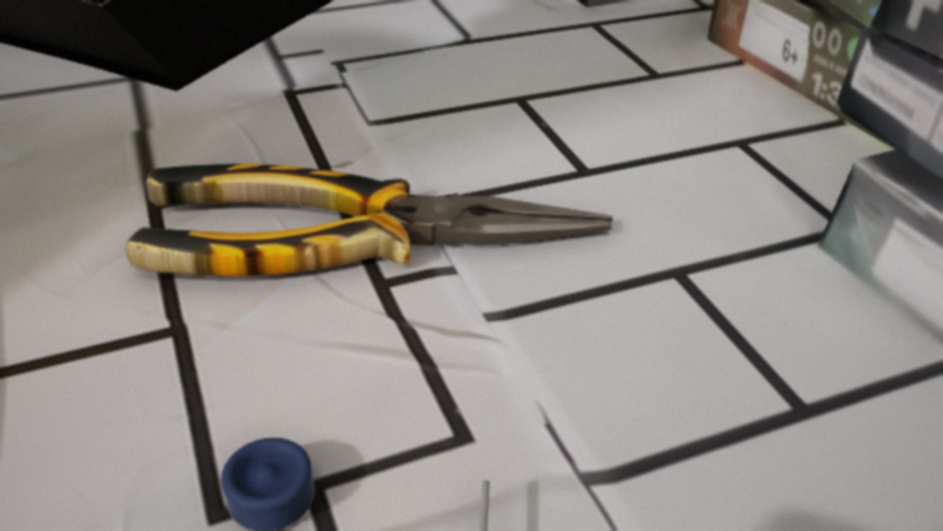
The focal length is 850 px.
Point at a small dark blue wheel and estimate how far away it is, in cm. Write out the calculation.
Pixel: (270, 480)
Edge pixels: (221, 484), (313, 484)
Size in the image = 313 − 221 = 92 px
Actual size ≈ 2.2 cm
Distance = focal length × actual size / size in the image = 850 × 2.2 / 92 = 20.3 cm
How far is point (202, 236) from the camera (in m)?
0.28
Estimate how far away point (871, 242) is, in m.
0.28
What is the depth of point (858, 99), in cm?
26.6
